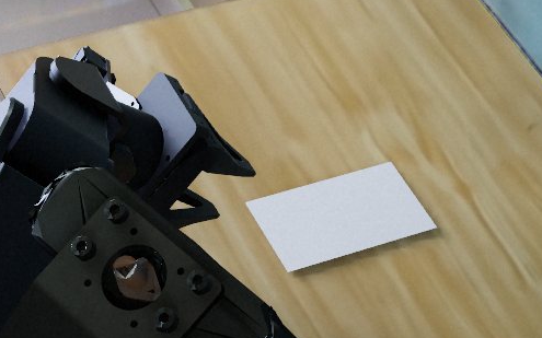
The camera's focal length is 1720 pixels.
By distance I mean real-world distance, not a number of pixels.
<question>How far does point 49,307 sit from point 313,228? A rough figure will do. Don't use digits.</question>
<answer>Three feet.</answer>
<question>Could you work out the distance between point 403,228 and point 102,244? A rough figure will do. Don't use digits.</question>
<answer>Three feet.</answer>
<question>For this image, determine the depth of the white paper @ 310,236. A rough figure will do. Don't use digits.</question>
<answer>Four feet.</answer>
<question>Need the closer of point 383,237 and point 49,307 to the camera.</question>
<answer>Point 49,307.</answer>
<question>point 403,228 or point 57,226 nearer to camera</question>
<answer>Point 57,226.</answer>
<question>What's the z-distance of point 179,108 from the camera? A rough figure will do. Don't use digits.</question>
<answer>Four feet.</answer>
<question>Tell which is farther away: point 313,228 or point 102,244.</question>
<answer>Point 313,228.</answer>
<question>Please compute the straight-line distance between point 57,226 and point 383,237. A rough figure will do. Don't use digits.</question>
<answer>Three feet.</answer>
